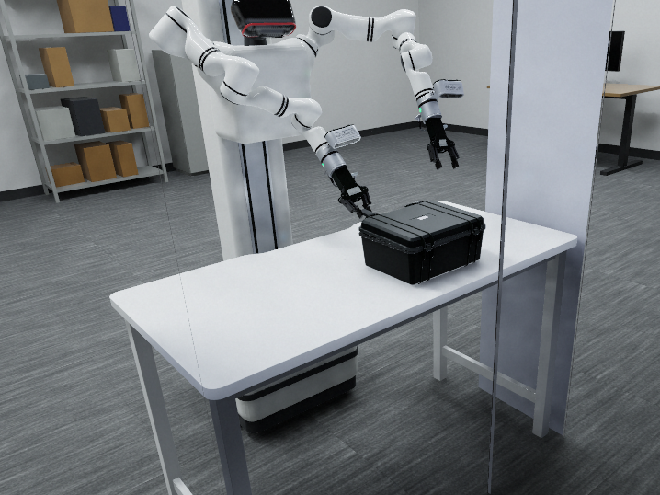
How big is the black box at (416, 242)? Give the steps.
True size ≈ 31.9 cm
Edges: (363, 250), (483, 233)
Apparent size = √((483 - 363)² + (250 - 233)²) = 121 px
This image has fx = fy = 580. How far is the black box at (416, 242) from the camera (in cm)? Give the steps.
Distance = focal length × true size / apparent size = 580 × 31.9 / 121 = 152.9 cm
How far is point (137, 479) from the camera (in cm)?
193.2
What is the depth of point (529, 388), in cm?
204.8
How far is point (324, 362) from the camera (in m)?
2.154
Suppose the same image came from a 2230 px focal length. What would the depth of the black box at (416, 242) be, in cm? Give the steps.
Distance = focal length × true size / apparent size = 2230 × 31.9 / 121 = 587.9 cm
